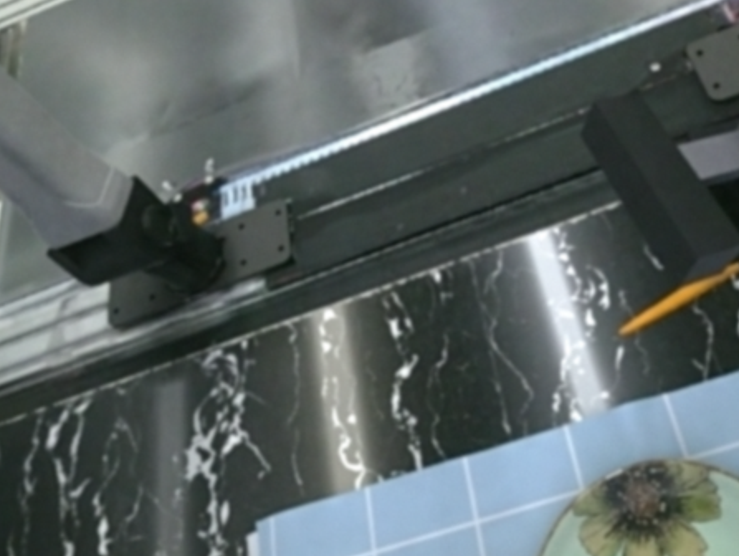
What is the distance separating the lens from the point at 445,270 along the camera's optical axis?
67.6 cm

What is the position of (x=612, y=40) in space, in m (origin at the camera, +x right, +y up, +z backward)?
(0.235, 0.229, -0.673)

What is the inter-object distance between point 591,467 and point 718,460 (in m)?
0.091

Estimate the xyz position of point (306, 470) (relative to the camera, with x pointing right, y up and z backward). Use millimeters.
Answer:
(-43, -149, -672)

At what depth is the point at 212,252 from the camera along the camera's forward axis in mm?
762

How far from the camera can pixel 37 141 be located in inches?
23.54

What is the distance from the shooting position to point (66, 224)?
2.099 ft

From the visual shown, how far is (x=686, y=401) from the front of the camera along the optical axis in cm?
54.9

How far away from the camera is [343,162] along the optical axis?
75.8cm

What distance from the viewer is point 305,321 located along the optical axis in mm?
722

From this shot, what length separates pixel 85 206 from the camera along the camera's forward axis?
2.057 feet

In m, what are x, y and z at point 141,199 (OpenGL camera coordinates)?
(-0.184, 0.073, -0.676)

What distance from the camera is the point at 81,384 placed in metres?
0.823
